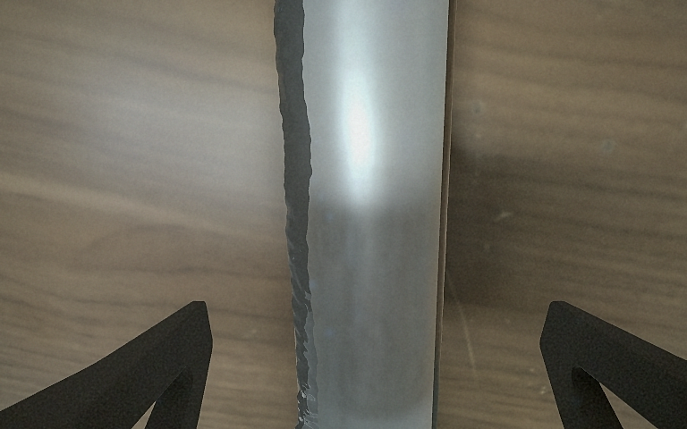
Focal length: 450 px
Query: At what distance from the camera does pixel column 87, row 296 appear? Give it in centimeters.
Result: Looks like 16 cm.
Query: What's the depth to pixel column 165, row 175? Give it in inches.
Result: I'd estimate 6 in.
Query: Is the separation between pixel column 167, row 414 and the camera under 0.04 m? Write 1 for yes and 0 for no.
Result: 0
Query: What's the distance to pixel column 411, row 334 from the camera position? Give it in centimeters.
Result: Roughly 12 cm from the viewpoint.
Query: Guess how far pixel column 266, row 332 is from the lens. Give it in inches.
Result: Looks like 7 in.
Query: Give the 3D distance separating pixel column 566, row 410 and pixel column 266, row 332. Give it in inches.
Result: That's roughly 4 in.
